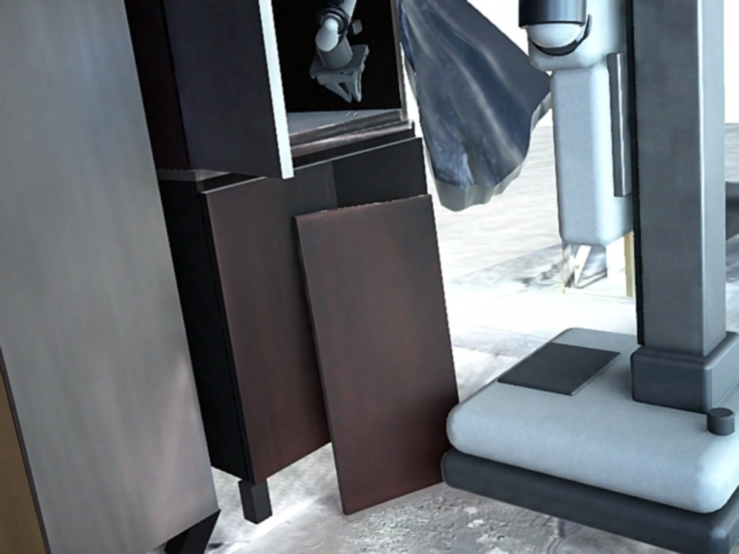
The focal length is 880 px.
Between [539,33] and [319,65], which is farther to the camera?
[319,65]

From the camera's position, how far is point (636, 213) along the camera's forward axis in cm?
137.1

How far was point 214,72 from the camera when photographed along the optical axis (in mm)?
1257

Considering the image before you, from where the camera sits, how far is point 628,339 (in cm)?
168.8

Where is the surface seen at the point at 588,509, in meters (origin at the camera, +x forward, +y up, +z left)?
(1.341, -0.356, -0.335)

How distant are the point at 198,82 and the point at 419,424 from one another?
734mm

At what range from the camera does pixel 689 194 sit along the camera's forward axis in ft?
4.267

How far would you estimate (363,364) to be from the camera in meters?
1.566

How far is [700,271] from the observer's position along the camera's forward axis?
4.343 feet

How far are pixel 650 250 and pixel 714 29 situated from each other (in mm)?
337

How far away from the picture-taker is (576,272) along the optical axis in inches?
120.50

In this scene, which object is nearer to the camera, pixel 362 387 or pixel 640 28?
pixel 640 28

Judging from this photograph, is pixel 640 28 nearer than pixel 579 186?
Yes

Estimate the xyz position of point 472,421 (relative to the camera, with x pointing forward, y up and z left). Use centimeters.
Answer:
(146.1, -24.2, -17.3)

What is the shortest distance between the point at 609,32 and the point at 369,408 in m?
0.751

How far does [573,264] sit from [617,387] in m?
1.519

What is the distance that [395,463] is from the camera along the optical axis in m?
1.605
